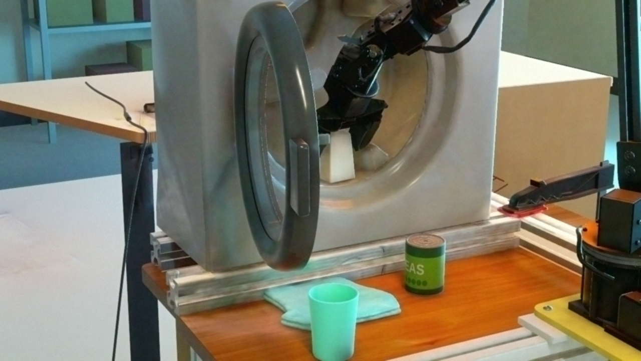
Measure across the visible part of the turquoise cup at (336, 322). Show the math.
Physical span ≈ 4.4 cm
Endpoints: (310, 322), (356, 322)
Span in pixels = 356 − 310 = 46 px
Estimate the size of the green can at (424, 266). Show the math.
Physical span ≈ 7.3 cm
Endpoints: (424, 296), (425, 233)
Span in pixels = √((425 − 424)² + (296 − 233)²) = 63 px
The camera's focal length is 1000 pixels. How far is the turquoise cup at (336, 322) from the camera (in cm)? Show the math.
Distance from the camera = focal length × physical span ÷ span in pixels = 1000 × 4.4 ÷ 46 = 95.7 cm
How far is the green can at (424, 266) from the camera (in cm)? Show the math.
Distance from the camera = focal length × physical span ÷ span in pixels = 1000 × 7.3 ÷ 63 = 115.9 cm
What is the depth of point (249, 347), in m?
1.002
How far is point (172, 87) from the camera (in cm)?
110.1
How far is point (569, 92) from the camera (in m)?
1.507
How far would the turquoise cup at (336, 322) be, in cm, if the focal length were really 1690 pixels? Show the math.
Distance from the camera = focal length × physical span ÷ span in pixels = 1690 × 4.4 ÷ 46 = 161.7 cm
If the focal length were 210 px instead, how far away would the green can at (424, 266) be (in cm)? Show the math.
Distance from the camera = focal length × physical span ÷ span in pixels = 210 × 7.3 ÷ 63 = 24.3 cm
